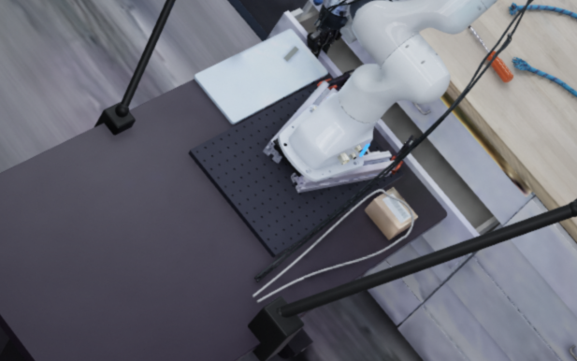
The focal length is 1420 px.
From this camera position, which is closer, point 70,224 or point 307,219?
point 70,224

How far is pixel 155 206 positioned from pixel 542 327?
1.102 m

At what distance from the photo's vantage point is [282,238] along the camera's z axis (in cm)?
311.9

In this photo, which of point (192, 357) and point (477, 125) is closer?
point (192, 357)

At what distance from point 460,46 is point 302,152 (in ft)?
1.961

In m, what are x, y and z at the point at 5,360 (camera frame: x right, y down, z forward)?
(-0.602, 0.383, 3.012)

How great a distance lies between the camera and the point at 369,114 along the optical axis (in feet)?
10.221

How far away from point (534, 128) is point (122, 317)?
1196 millimetres

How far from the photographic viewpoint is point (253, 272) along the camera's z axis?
305.3cm

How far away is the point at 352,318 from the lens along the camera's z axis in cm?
402.5

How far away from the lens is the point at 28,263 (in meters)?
2.834

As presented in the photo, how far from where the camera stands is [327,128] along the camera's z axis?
3.152 m

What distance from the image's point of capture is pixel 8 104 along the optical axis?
392.0cm

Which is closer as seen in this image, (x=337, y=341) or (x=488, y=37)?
(x=488, y=37)

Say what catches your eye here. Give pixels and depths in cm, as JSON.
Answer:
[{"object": "orange screwdriver", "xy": [505, 76], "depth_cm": 349.4}, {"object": "white rectangular slab", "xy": [269, 63], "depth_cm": 339.2}, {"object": "drawer", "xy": [449, 143], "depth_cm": 353.4}]

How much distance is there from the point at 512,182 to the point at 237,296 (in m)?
0.826

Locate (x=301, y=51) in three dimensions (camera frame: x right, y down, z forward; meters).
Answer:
(0.032, -0.314, 3.457)

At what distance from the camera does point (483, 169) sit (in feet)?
11.454
